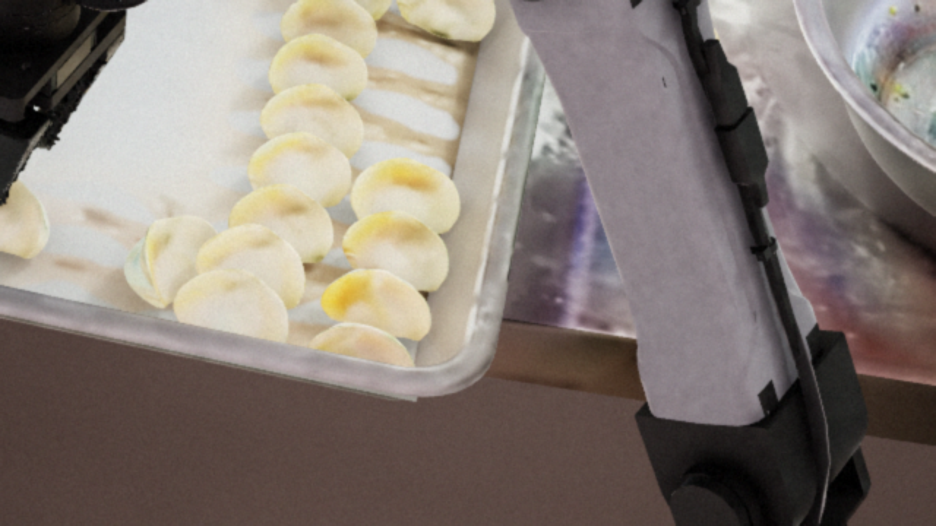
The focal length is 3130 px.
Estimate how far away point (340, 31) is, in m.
1.565
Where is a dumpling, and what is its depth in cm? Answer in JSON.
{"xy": [340, 303], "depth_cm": 143.7}
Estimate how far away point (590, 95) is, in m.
1.165
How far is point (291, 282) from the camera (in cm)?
144.1
